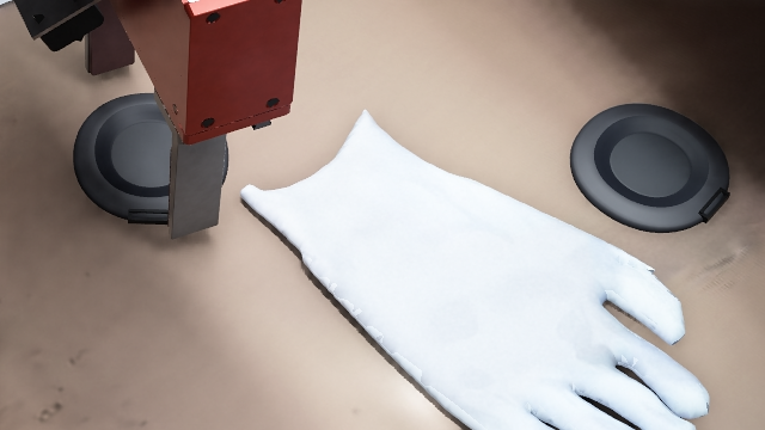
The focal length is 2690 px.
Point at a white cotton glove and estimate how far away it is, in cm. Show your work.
Location: (427, 241)
Edges: (273, 189), (691, 418)
Size in the image = sqrt((691 - 273)^2 + (418 - 189)^2) = 477 px
Real size: about 19.4 cm
Distance from the camera = focal length * real size / size in the image = 2690 * 19.4 / 477 = 109.4 cm
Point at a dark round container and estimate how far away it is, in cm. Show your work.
Location: (658, 167)
Edges: (578, 132), (723, 204)
Size in the image = sqrt((723 - 578)^2 + (204 - 132)^2) = 162 px
Real size: about 6.9 cm
Distance from the camera = focal length * real size / size in the image = 2690 * 6.9 / 162 = 114.6 cm
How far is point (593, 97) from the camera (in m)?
1.159
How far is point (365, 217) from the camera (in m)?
1.101
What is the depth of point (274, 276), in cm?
109.3
